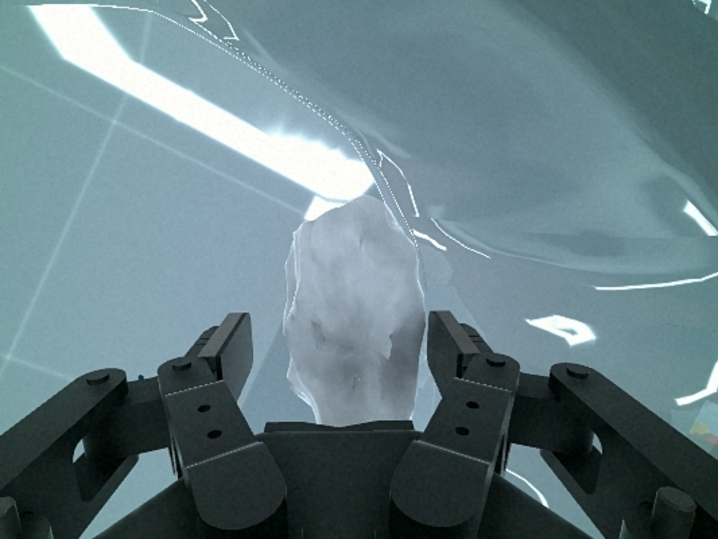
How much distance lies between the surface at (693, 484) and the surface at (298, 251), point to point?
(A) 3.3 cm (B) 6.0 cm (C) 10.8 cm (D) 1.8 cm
(C) 10.8 cm
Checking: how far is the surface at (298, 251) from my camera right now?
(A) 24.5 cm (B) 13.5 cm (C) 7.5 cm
(B) 13.5 cm
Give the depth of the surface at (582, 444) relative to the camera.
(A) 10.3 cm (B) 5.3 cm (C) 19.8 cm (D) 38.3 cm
(A) 10.3 cm
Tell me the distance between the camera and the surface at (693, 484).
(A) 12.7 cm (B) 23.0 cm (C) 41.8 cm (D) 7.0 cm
(D) 7.0 cm
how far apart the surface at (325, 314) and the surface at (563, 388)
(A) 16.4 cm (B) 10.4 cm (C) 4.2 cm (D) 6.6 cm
(D) 6.6 cm
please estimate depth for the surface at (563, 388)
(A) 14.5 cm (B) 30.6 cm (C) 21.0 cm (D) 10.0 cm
(D) 10.0 cm
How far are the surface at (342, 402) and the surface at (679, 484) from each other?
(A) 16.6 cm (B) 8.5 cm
(B) 8.5 cm
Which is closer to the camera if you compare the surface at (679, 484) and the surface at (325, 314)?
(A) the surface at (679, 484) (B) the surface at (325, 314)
(A) the surface at (679, 484)
